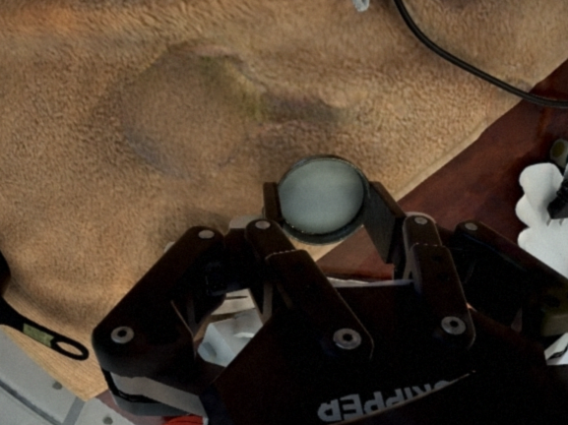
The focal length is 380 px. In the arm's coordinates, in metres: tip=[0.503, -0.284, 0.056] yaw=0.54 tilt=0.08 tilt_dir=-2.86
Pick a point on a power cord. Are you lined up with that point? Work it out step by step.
Power cord: at (562, 212)
Going straight down, the gripper lands at: (313, 163)
Offset right in the picture ≈ 0.182 m
Offset up in the picture ≈ -0.024 m
Picture right, in the arm's axes = (cos(yaw), sin(yaw)) = (cos(0.54), sin(0.54)) = (0.858, 0.514)
Picture up, in the arm's axes = (-sin(yaw), cos(yaw)) = (-0.514, 0.858)
Move = offset right × picture right + offset up × picture up = 0.182 × (0.858, 0.514) + (-0.024) × (-0.514, 0.858) = (0.168, 0.073) m
New position = tip + move = (0.503, -0.284) + (0.168, 0.073) = (0.671, -0.211) m
Distance to move = √(0.168² + 0.073²) = 0.183 m
Lined up (within 0.02 m)? 0.183 ≥ 0.02, so no
